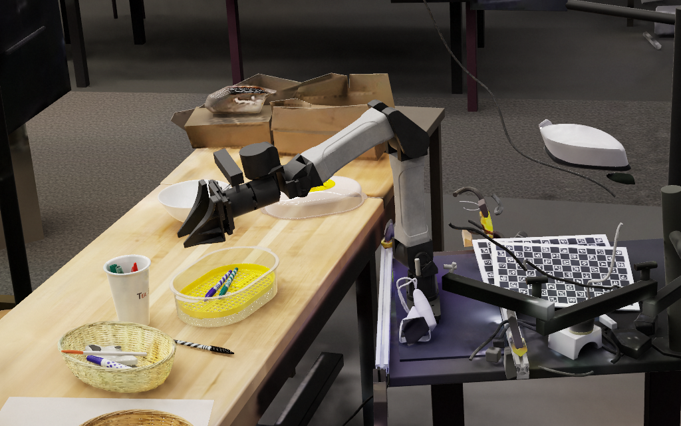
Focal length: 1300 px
How far from the camera would you say the spot at pixel (543, 353) is? In centimeters, please.

261

How far apart, point to point, are the spot at pixel (579, 419) and the pale yellow wicker basket at (119, 383)? In centimeters, please.

196

Which is the more distant of the spot at pixel (106, 270) and the spot at pixel (579, 419)?

spot at pixel (579, 419)

i need the depth for the pale yellow wicker basket at (119, 383)
In centimeters, please.

231

More than 180 centimetres between the camera and the spot at pixel (286, 423)?

yes

Let me check the distance from the spot at pixel (286, 423) to the spot at pixel (305, 176). In centimeters, please.

140

